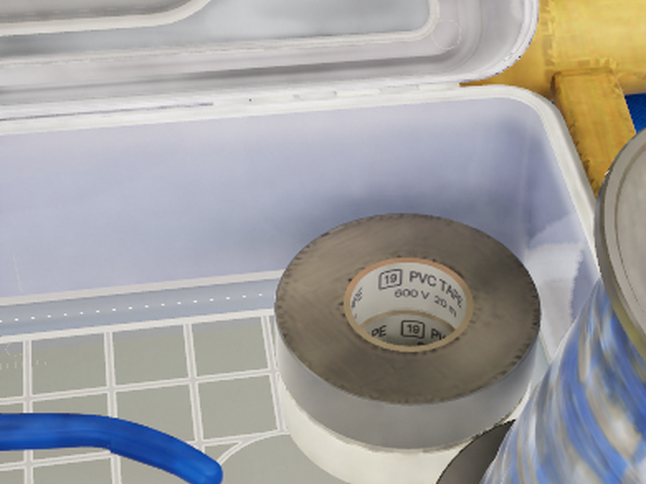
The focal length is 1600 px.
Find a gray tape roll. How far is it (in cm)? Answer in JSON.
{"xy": [347, 360], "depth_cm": 43.4}
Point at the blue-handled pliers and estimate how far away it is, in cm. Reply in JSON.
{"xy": [194, 466], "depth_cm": 44.0}
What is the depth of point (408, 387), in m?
0.43
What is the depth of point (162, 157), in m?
0.46
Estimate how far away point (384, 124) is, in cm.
46.5
